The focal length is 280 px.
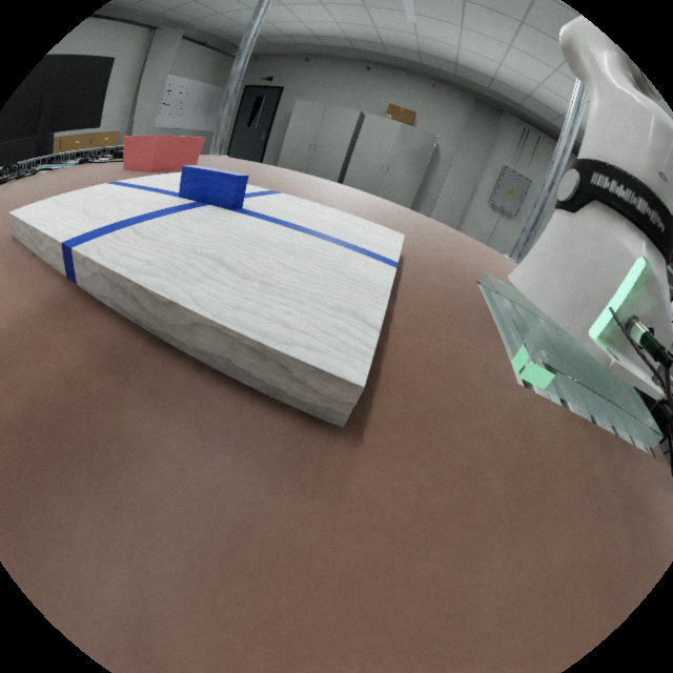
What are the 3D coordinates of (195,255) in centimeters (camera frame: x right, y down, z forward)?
(-6.1, -3.5, 10.6)

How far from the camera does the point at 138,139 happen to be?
0.320 metres

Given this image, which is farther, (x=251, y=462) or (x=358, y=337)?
(x=358, y=337)

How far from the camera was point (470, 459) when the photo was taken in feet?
0.289

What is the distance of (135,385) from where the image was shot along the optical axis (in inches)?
2.81

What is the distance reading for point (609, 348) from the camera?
14.5cm

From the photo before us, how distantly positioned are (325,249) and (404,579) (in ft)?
0.504

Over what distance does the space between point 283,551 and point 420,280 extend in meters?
0.219

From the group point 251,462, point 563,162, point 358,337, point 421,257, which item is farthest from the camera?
point 563,162

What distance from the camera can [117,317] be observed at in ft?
0.296

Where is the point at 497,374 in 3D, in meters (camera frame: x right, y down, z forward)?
(0.094, 0.022, 0.142)

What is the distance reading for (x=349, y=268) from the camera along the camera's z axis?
0.460ft

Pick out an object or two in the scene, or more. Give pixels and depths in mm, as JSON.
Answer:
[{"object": "square board", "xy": [256, 286], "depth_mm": 99}, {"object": "pink box", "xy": [135, 156], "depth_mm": 342}]

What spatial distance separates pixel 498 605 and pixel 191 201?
271mm

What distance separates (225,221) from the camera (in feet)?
0.496

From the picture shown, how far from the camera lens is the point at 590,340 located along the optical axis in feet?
0.470

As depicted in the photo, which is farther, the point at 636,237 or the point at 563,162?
the point at 563,162

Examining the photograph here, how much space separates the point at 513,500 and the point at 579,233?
200mm
